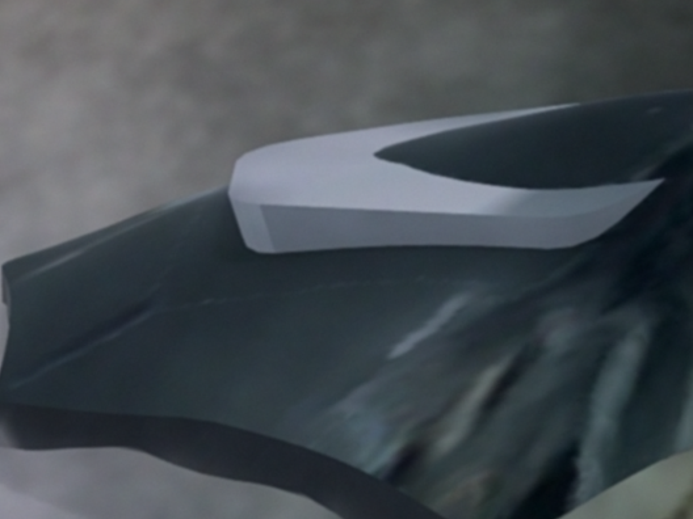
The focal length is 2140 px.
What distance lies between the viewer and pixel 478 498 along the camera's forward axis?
557mm

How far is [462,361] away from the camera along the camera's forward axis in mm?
573

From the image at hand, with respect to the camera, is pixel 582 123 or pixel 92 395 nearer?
pixel 582 123

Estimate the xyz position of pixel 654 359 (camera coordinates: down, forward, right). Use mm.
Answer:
(26, 555, 79)

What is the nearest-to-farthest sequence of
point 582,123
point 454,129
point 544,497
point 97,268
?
point 544,497 → point 582,123 → point 454,129 → point 97,268

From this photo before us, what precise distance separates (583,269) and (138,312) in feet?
0.490

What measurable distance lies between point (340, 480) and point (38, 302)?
15.0 centimetres

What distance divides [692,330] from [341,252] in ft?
0.353

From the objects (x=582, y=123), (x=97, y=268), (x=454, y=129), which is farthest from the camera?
(x=97, y=268)

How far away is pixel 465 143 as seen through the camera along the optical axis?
2.021 ft

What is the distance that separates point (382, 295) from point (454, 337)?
28 millimetres

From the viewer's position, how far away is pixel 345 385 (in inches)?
23.04

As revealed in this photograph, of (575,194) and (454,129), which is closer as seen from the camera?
(575,194)

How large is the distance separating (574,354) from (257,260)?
112 mm

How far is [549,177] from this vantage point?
23.01 inches

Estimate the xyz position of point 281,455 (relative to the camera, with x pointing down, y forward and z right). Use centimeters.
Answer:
(5.5, 59.4, -1.8)

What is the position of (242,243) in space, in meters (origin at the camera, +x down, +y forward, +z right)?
(-0.005, 0.641, -0.031)

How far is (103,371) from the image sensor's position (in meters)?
0.640

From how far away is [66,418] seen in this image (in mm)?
645

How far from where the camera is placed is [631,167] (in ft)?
1.878

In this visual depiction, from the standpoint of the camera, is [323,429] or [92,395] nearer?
[323,429]

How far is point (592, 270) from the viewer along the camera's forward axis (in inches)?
22.32

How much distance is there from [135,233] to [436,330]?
0.146 m
